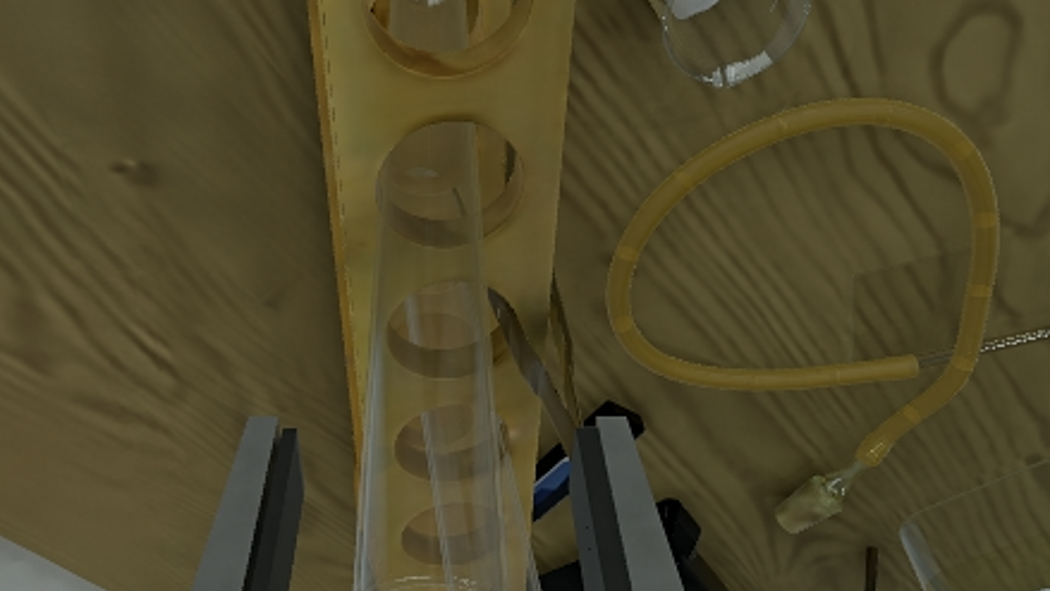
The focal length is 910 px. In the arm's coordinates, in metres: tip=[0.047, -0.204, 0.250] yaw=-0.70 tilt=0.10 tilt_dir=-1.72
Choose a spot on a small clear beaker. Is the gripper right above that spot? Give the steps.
Small clear beaker: at (740, 41)
Where the gripper would land: (407, 5)
Offset right in the picture ~ 0.092 m
Offset up in the picture ~ -0.010 m
Picture right, in the arm's axes = (cos(yaw), sin(yaw)) = (cos(-0.70), sin(-0.70)) = (0.765, -0.644)
Picture up, in the arm's axes = (-sin(yaw), cos(yaw)) = (0.644, 0.765)
Move = offset right * picture right + offset up * picture up = 0.092 * (0.765, -0.644) + (-0.010) * (0.644, 0.765) = (0.064, -0.067) m
Goal = tip + move = (0.047, -0.204) + (0.064, -0.067) = (0.111, -0.271) m
Length of the move = sqrt(0.064**2 + (-0.067)**2) = 0.093 m
Lined up (within 0.02 m)? 0.093 >= 0.02, so no
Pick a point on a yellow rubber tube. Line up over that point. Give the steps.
Yellow rubber tube: at (914, 120)
Where the gripper would land: (407, 5)
Offset right in the picture ~ 0.169 m
Offset up in the picture ~ -0.052 m
Picture right, in the arm's axes = (cos(yaw), sin(yaw)) = (cos(-0.70), sin(-0.70)) = (0.765, -0.644)
Picture up, in the arm's axes = (-sin(yaw), cos(yaw)) = (0.644, 0.765)
Move = offset right * picture right + offset up * picture up = 0.169 * (0.765, -0.644) + (-0.052) * (0.644, 0.765) = (0.096, -0.149) m
Goal = tip + move = (0.047, -0.204) + (0.096, -0.149) = (0.143, -0.353) m
Length of the move = sqrt(0.096**2 + (-0.149)**2) = 0.177 m
Already lined up (within 0.02 m)? 0.177 >= 0.02, so no
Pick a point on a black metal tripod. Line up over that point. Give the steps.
Black metal tripod: at (871, 580)
Where the gripper would land: (407, 5)
Offset right in the picture ~ 0.239 m
Offset up in the picture ~ -0.322 m
Picture right, in the arm's axes = (cos(yaw), sin(yaw)) = (cos(-0.70), sin(-0.70)) = (0.765, -0.644)
Picture up, in the arm's axes = (-sin(yaw), cos(yaw)) = (0.644, 0.765)
Move = offset right * picture right + offset up * picture up = 0.239 * (0.765, -0.644) + (-0.322) * (0.644, 0.765) = (-0.025, -0.400) m
Goal = tip + move = (0.047, -0.204) + (-0.025, -0.400) = (0.022, -0.604) m
Length of the move = sqrt((-0.025)**2 + (-0.400)**2) = 0.401 m
Already lined up (within 0.02 m)? 0.401 >= 0.02, so no
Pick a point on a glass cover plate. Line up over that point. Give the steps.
Glass cover plate: at (898, 324)
Where the gripper would land: (407, 5)
Offset right in the picture ~ 0.201 m
Offset up in the picture ~ -0.151 m
Picture right, in the arm's axes = (cos(yaw), sin(yaw)) = (cos(-0.70), sin(-0.70)) = (0.765, -0.644)
Picture up, in the arm's axes = (-sin(yaw), cos(yaw)) = (0.644, 0.765)
Move = offset right * picture right + offset up * picture up = 0.201 * (0.765, -0.644) + (-0.151) * (0.644, 0.765) = (0.057, -0.245) m
Goal = tip + move = (0.047, -0.204) + (0.057, -0.245) = (0.104, -0.449) m
Length of the move = sqrt(0.057**2 + (-0.245)**2) = 0.252 m
Already lined up (within 0.02 m)? 0.252 >= 0.02, so no
